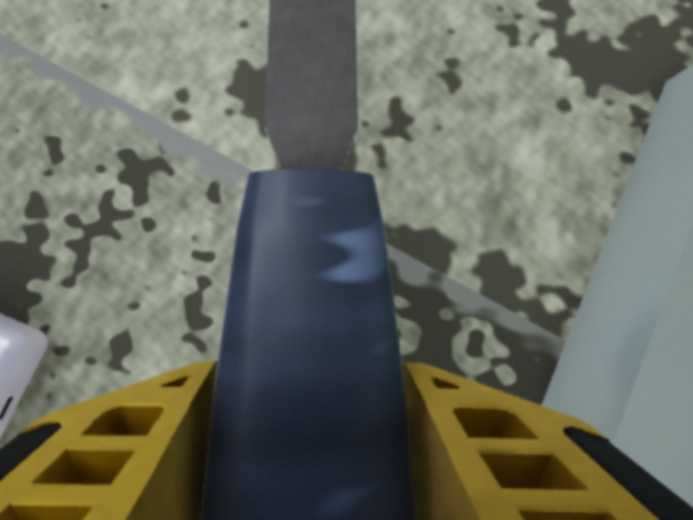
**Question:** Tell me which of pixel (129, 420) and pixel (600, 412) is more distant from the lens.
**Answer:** Pixel (600, 412).

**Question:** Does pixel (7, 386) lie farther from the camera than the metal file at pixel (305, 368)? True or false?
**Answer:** True.

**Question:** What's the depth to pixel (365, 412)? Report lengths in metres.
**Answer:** 0.073 m.

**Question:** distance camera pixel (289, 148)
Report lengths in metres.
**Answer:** 0.086 m.

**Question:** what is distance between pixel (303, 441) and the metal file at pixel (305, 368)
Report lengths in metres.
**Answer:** 0.012 m.

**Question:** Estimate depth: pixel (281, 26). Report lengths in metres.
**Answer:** 0.089 m.

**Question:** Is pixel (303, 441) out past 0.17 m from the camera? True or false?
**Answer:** False.

